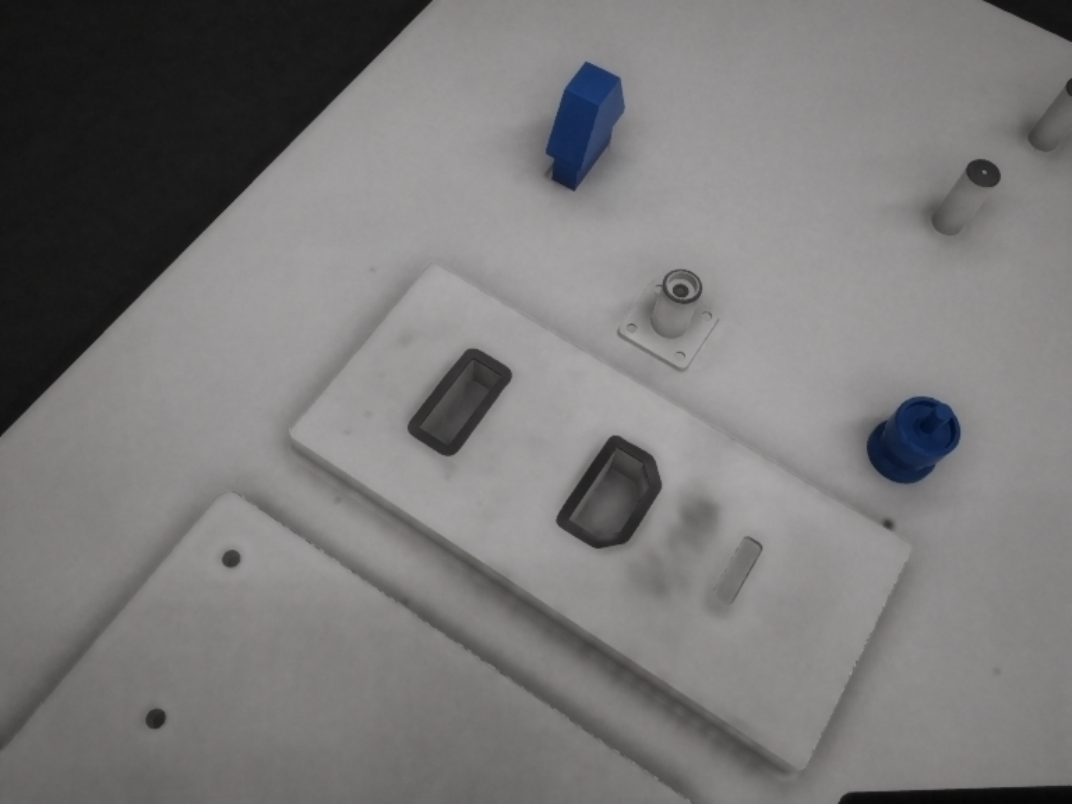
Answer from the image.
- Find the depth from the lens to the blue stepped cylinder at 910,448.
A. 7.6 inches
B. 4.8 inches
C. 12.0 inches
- A
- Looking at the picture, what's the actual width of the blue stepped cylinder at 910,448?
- 0.5 inches.
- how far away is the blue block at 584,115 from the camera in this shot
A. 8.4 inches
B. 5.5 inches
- A
